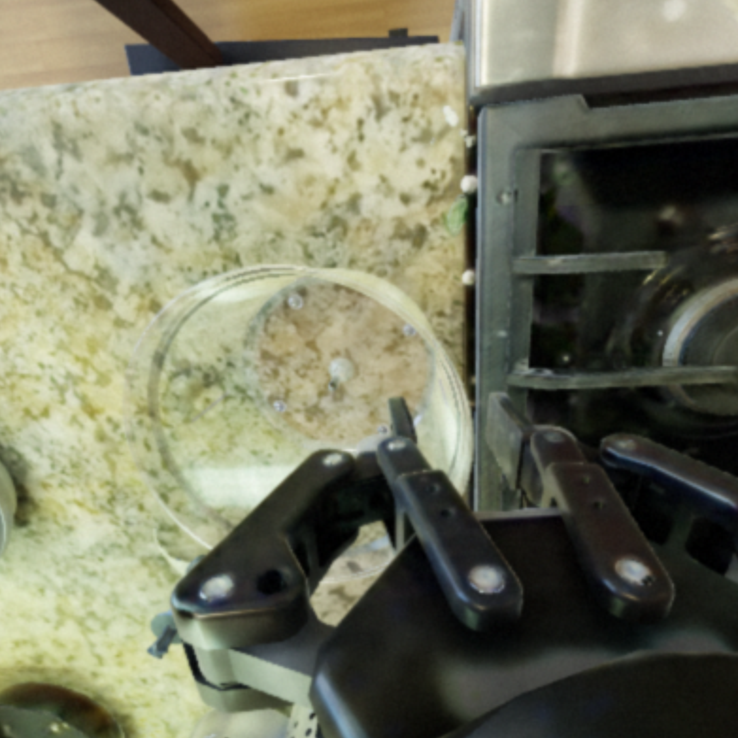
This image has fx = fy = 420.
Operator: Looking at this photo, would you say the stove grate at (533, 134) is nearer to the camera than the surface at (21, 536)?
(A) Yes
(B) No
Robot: (A)
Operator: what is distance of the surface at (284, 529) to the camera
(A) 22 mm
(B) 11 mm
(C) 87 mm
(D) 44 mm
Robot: (C)
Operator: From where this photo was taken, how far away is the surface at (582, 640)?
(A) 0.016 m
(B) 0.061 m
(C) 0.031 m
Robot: (B)
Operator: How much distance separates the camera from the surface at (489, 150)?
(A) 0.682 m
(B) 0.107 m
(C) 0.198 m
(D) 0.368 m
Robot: (C)
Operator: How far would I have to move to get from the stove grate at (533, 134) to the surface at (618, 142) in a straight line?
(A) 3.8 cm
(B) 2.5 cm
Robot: (A)
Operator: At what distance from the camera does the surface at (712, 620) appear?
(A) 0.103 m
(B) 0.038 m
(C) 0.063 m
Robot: (C)
